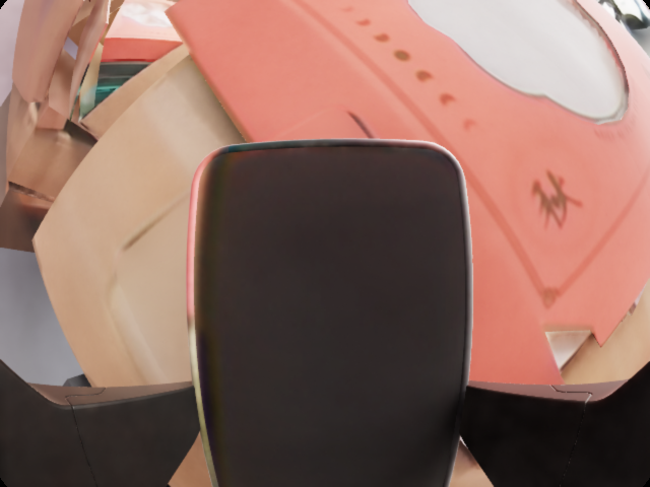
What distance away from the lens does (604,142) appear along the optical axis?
106 millimetres

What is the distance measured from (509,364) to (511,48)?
210 millimetres

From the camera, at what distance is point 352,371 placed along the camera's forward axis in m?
0.065

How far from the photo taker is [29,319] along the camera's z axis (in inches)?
31.38

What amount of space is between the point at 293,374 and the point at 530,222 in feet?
0.437

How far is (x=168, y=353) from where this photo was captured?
123 millimetres

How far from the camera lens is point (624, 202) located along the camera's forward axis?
0.103 meters

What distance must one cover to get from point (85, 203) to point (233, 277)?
0.157m

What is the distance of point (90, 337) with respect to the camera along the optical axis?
0.124 metres

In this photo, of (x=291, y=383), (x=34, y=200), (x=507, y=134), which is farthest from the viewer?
(x=34, y=200)

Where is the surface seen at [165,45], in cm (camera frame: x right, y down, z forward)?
(-38.6, -47.9, 46.5)

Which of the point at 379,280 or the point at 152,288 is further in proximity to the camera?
the point at 152,288

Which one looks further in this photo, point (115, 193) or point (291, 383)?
point (115, 193)

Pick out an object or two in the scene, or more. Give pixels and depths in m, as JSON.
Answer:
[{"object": "black phone", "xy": [299, 341], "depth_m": 0.067}]

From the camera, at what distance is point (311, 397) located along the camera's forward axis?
0.213ft

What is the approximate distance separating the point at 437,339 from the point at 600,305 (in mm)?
147

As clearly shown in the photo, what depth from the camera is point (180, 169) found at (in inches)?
5.35

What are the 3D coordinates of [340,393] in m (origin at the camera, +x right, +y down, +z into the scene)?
(0.004, 0.039, 0.065)
